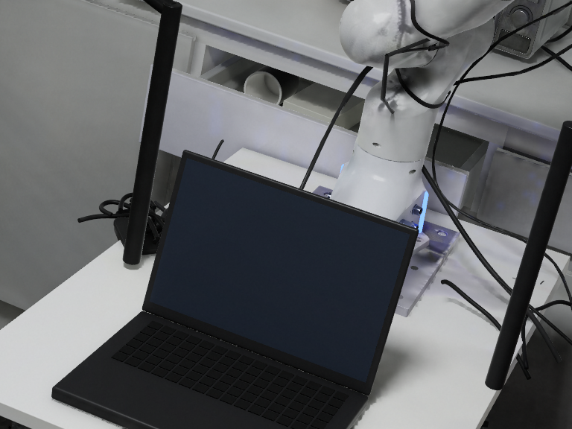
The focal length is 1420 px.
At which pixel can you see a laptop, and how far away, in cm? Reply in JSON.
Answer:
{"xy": [252, 277], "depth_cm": 184.1}

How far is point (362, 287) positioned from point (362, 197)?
370 millimetres

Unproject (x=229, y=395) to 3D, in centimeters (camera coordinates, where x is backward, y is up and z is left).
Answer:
(-175.1, -22.3, 7.0)

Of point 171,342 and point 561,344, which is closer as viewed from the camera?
point 171,342

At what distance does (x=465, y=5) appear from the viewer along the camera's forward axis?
195.9 centimetres

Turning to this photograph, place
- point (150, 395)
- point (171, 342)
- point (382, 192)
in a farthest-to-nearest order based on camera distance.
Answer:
point (382, 192) > point (171, 342) > point (150, 395)

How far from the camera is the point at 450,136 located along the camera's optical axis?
282.6 cm

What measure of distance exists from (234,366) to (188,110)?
802 millimetres

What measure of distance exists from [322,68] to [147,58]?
1.148ft

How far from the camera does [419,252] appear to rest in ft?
7.25

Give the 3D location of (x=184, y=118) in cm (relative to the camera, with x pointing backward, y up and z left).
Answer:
(-252.1, 17.1, 18.0)

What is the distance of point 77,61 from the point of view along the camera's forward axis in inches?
109.33

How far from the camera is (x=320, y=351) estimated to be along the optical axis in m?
1.82

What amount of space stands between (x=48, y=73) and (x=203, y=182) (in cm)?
105.8

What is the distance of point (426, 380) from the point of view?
6.232ft

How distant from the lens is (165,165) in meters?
2.78

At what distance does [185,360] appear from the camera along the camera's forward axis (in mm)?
1805

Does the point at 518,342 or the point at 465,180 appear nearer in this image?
the point at 518,342
